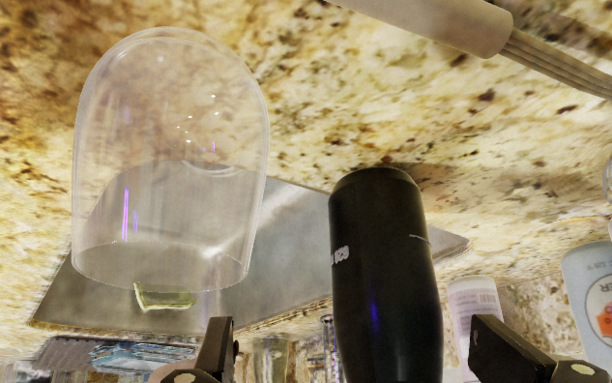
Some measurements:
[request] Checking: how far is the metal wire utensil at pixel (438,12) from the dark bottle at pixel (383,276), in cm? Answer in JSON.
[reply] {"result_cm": 15.1}
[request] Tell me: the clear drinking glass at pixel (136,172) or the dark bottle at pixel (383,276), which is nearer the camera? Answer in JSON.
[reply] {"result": "clear drinking glass"}
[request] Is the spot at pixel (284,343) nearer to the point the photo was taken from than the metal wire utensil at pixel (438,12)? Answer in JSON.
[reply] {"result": false}
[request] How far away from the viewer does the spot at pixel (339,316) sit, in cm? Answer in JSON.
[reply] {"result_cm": 26.9}
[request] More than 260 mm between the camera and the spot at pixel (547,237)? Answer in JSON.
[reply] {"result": true}
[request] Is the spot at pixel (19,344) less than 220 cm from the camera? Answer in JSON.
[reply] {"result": true}
